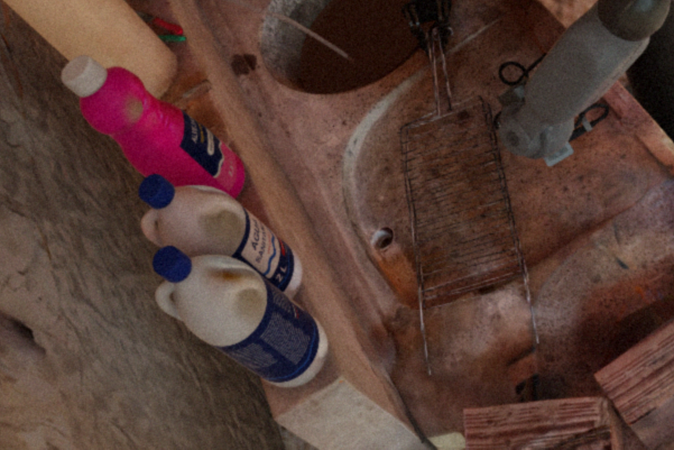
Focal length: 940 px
dist the pink bottle at pixel (171, 131) to the white bleach bottle at pixel (282, 351) (m): 0.35
the white bleach bottle at pixel (282, 351)_width (m): 0.10
